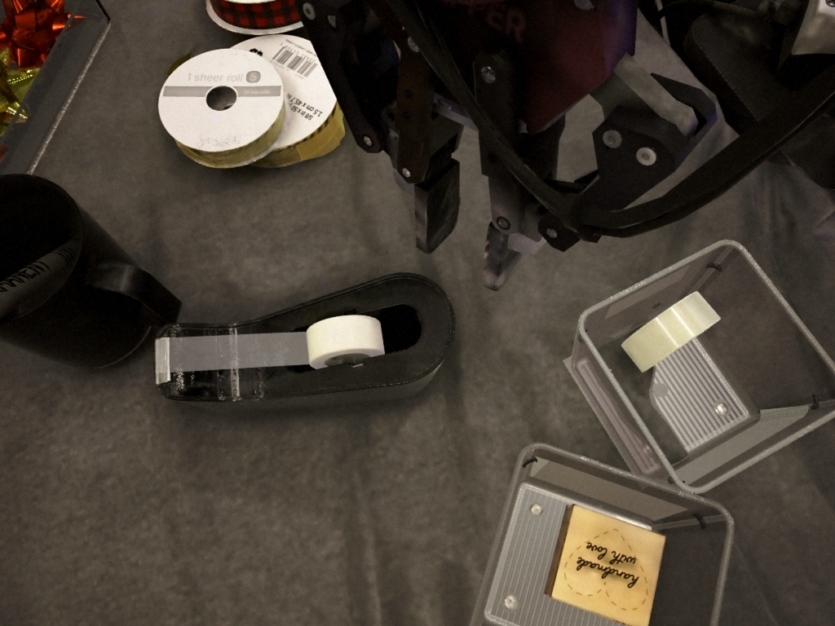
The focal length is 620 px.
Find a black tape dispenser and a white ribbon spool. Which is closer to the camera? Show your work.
Black tape dispenser: at (267, 352), depth ≈ 33.7 cm
White ribbon spool: at (191, 79), depth ≈ 41.4 cm
Comparison: 33.7 < 41.4
Answer: black tape dispenser
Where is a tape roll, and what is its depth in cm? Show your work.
Location: (656, 344)
Endpoints: (631, 357), (709, 304)
Size in the image = √((709 - 631)² + (357 - 304)²) = 94 px
Real size ≈ 5.1 cm
Depth = focal length · real size / size in the image = 620 · 5.1 / 94 = 33.6 cm
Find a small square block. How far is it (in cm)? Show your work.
Location: (629, 562)
Endpoints: (591, 612), (622, 520)
Size in the image = √((622 - 591)² + (612 - 520)²) = 97 px
Real size ≈ 4.9 cm
Depth = focal length · real size / size in the image = 620 · 4.9 / 97 = 31.3 cm
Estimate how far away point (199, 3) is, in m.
0.49
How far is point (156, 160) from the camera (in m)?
0.44
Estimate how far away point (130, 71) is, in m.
0.47
